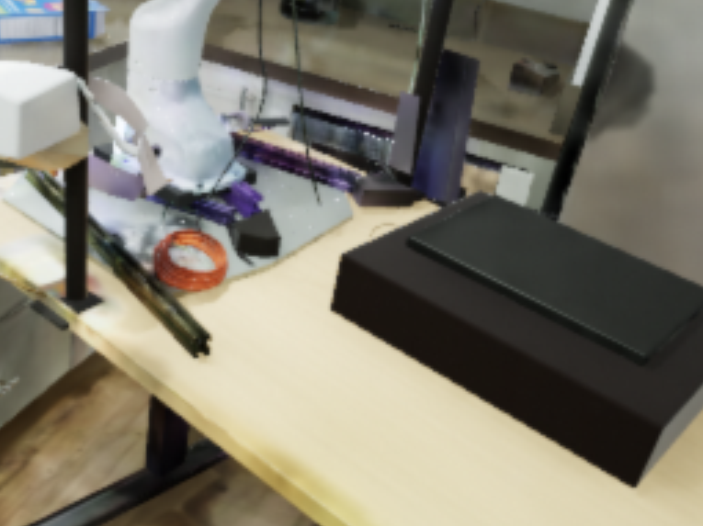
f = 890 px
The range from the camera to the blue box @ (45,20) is 1.77 metres.
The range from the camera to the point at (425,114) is 1.50 metres.
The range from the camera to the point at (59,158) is 0.97 metres.
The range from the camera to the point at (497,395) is 1.07 metres.
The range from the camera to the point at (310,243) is 1.36 metres.
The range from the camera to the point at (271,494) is 2.08 metres.
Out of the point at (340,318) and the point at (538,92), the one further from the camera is the point at (538,92).
